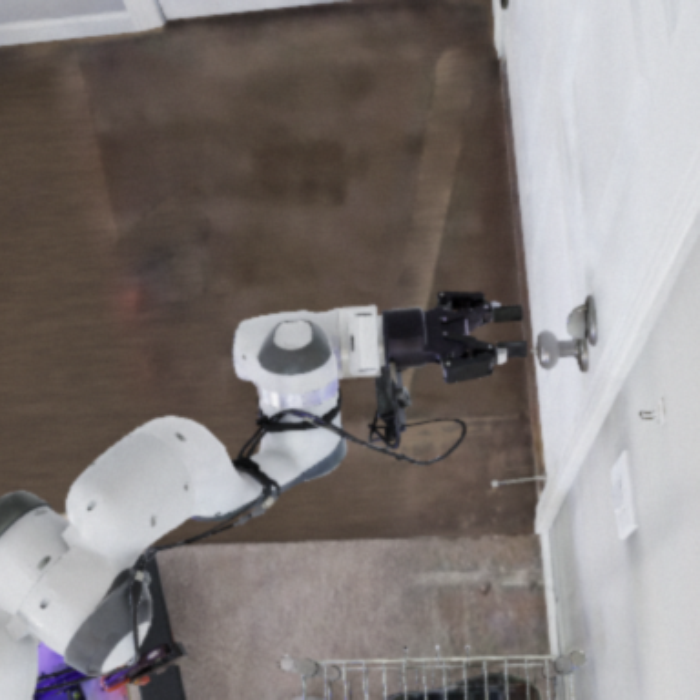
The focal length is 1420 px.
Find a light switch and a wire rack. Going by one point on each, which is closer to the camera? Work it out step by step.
Light switch: at (618, 469), depth ~ 150.1 cm
Wire rack: at (567, 662), depth ~ 187.0 cm
Depths: 150.1 < 187.0
Closer to the camera: light switch
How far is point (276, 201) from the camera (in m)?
2.990
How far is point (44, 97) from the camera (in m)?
3.131
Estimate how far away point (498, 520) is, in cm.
276.2
